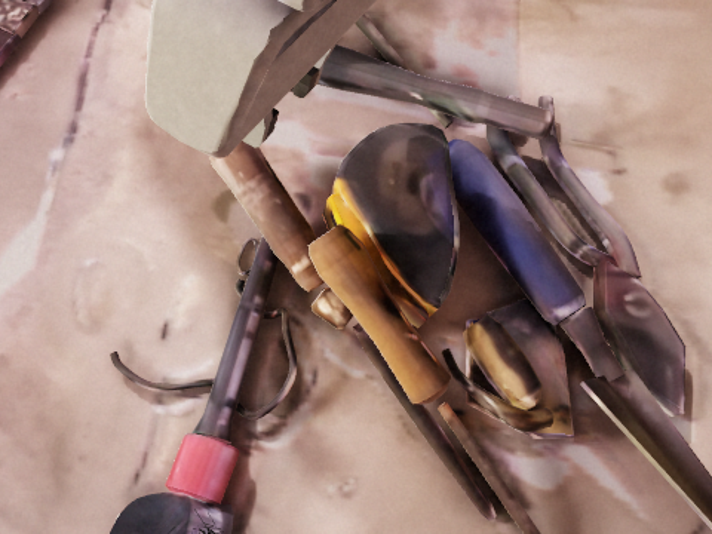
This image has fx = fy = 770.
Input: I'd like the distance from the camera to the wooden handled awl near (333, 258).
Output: 0.445 m
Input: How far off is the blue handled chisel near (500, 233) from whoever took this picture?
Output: 0.502 m
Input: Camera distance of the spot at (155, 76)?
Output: 0.296 m
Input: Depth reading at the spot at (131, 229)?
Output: 0.497 m
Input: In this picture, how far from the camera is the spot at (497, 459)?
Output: 0.490 m
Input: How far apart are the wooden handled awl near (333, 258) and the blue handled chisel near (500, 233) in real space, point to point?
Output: 0.124 m
